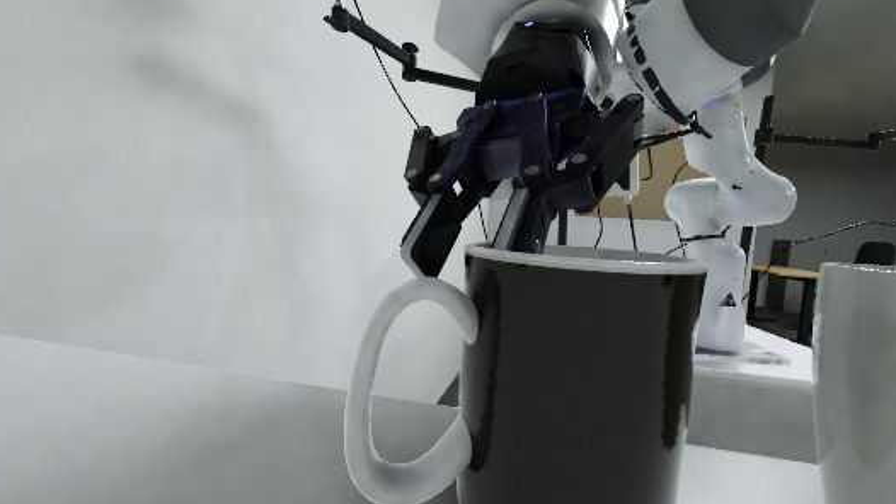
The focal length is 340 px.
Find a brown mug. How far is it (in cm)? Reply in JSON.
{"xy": [626, 324], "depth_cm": 9.3}
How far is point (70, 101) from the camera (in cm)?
43.4
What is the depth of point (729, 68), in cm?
25.5
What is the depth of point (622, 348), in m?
0.094
